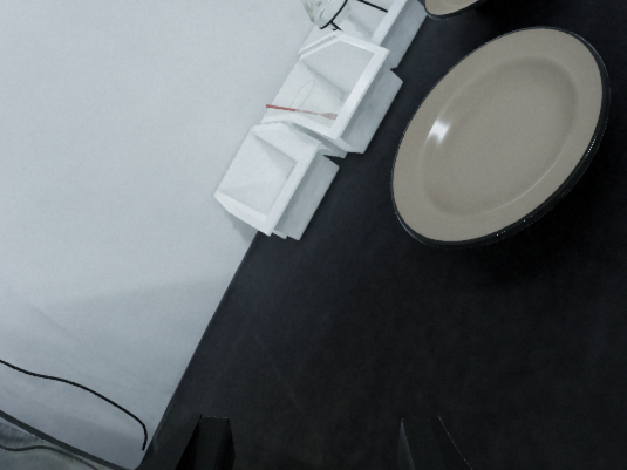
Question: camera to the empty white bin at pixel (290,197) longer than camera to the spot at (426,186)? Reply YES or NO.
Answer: YES

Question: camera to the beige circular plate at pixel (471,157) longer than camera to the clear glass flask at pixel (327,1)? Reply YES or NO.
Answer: NO

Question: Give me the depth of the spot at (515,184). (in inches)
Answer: 11.5

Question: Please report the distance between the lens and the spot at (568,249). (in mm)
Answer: 259

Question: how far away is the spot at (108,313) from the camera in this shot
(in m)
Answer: 0.754

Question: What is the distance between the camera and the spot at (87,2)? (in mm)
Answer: 604

